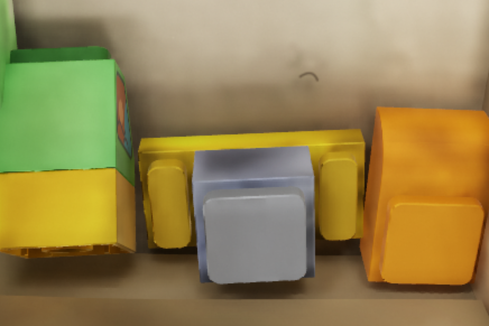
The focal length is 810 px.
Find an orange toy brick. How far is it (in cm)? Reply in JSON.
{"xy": [418, 179], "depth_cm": 22.3}
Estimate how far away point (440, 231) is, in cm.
22.5
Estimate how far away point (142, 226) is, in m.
0.249
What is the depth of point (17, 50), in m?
0.213
